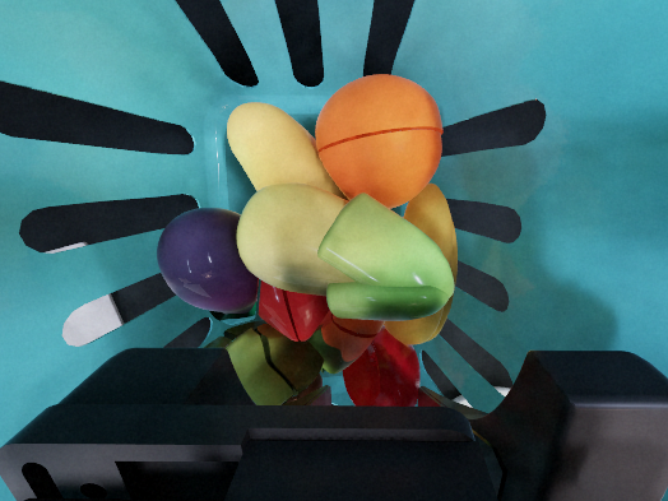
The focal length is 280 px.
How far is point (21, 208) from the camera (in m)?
0.07
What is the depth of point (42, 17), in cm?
7.5
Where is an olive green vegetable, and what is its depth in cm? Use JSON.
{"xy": [295, 365], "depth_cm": 12.2}
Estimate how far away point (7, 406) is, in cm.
7.2
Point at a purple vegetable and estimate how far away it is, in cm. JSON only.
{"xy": [203, 260], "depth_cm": 9.7}
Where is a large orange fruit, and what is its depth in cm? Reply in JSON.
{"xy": [397, 179], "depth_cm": 10.9}
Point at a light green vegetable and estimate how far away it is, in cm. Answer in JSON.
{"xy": [360, 263], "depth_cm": 8.9}
